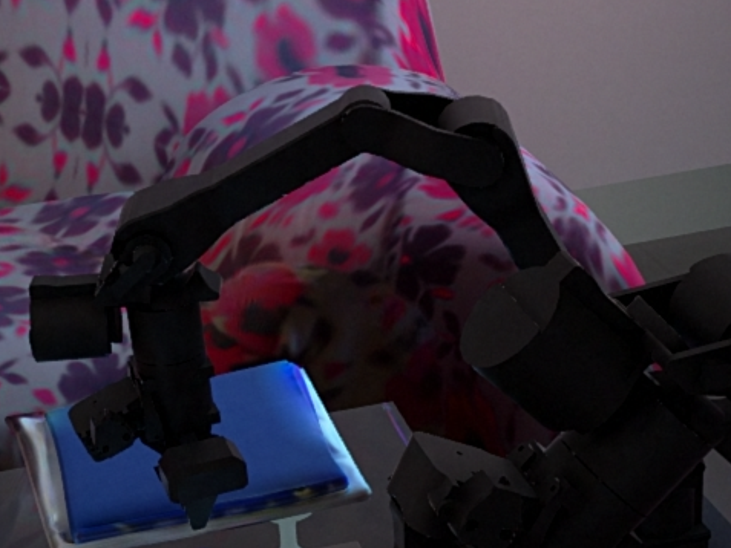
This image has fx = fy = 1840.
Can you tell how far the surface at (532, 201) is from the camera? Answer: Around 135 cm.
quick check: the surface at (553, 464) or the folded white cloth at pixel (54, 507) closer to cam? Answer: I'd say the surface at (553, 464).
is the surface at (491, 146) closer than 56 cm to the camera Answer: nope
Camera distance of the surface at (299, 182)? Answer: I'd estimate 135 cm.
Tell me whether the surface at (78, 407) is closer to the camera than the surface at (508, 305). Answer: nope
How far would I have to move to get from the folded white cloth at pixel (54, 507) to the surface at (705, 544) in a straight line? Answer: Best guess: 55 cm.
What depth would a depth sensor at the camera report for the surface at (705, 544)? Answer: Depth: 148 cm.
